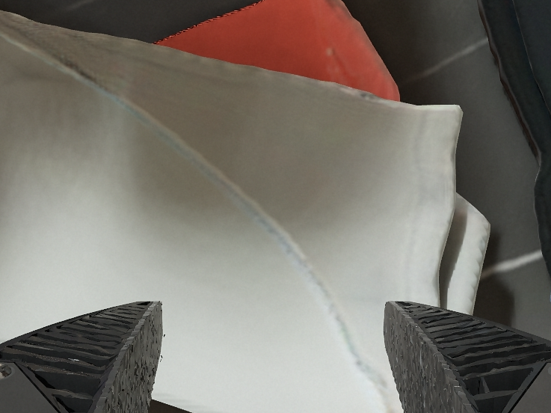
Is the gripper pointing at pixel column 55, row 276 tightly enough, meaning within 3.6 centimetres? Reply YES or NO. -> NO
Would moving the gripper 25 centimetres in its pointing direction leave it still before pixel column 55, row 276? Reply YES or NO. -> NO
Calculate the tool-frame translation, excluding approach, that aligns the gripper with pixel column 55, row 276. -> 8.1 centimetres left / 3.3 centimetres down
